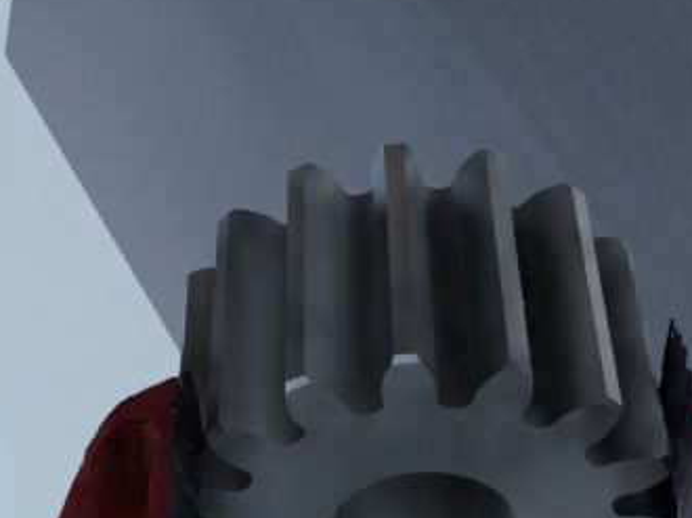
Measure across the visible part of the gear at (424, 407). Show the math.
Physical size ≈ 3.8 cm
Edge pixels: (203, 430), (656, 385)
Size in the image = √((656 − 203)² + (430 − 385)²) = 455 px
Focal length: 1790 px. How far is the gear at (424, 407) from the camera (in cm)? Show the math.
Depth = focal length × physical size ÷ size in the image = 1790 × 3.8 ÷ 455 = 14.9 cm
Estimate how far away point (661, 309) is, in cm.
45.1
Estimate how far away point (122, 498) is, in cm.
15.2
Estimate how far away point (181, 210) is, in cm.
92.2
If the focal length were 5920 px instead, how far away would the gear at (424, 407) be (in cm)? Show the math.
Depth = focal length × physical size ÷ size in the image = 5920 × 3.8 ÷ 455 = 49.4 cm
